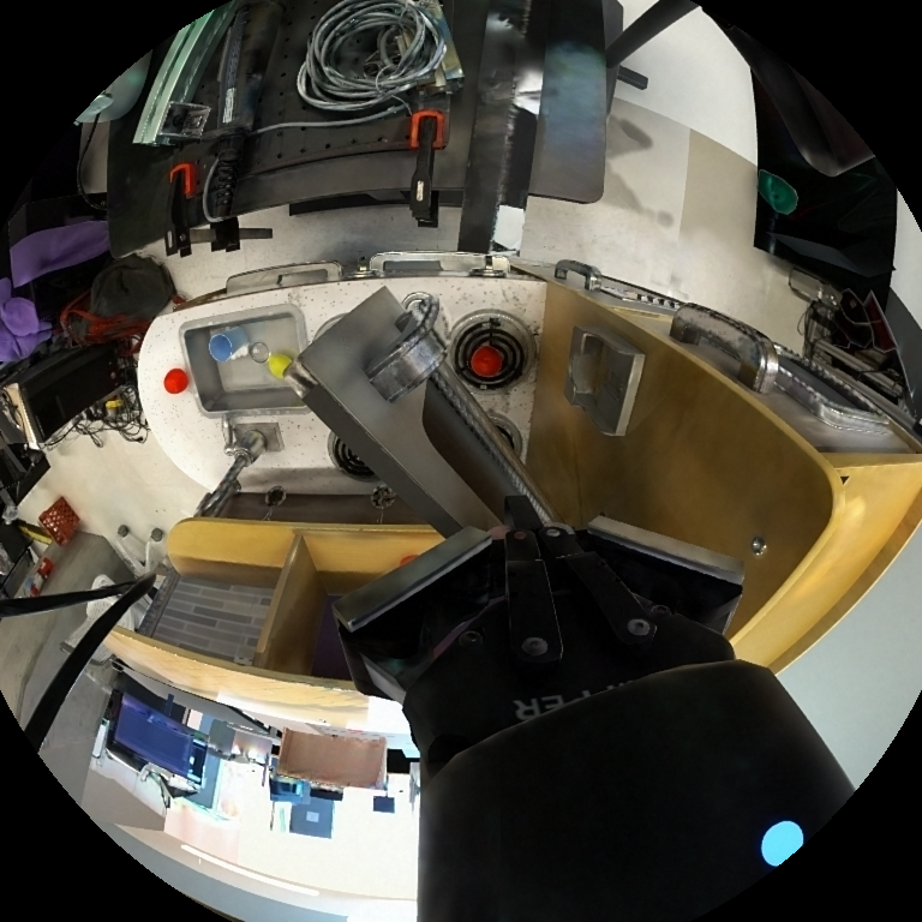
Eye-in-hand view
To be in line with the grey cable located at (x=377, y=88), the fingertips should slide nine centimetres left.
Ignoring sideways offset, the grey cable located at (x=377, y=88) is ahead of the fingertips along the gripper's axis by nine centimetres.
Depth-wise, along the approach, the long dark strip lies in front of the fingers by fifteen centimetres.
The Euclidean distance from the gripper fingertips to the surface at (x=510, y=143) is thirty-two centimetres.
